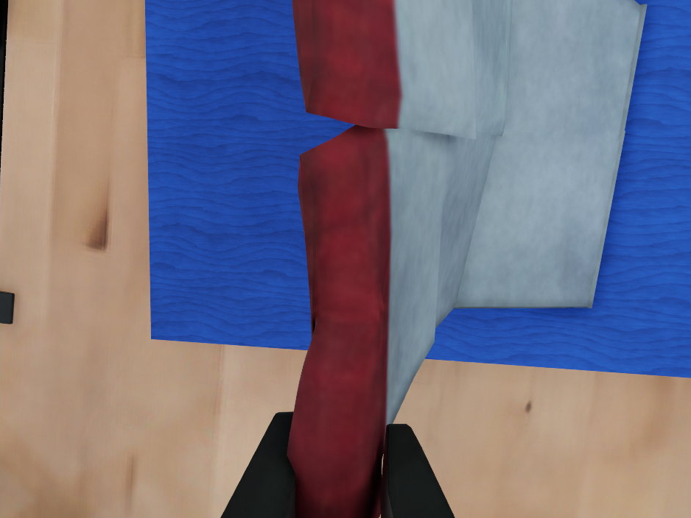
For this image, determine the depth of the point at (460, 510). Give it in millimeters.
The point at (460, 510) sits about 433 millimeters away.
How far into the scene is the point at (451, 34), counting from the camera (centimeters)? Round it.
About 16 centimeters.
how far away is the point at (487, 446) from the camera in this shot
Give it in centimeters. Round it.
Looks like 42 centimeters.
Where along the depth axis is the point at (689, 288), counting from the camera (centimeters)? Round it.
Roughly 31 centimeters.
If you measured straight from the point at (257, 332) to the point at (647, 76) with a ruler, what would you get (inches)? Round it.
Roughly 9 inches.
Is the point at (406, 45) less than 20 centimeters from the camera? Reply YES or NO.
YES
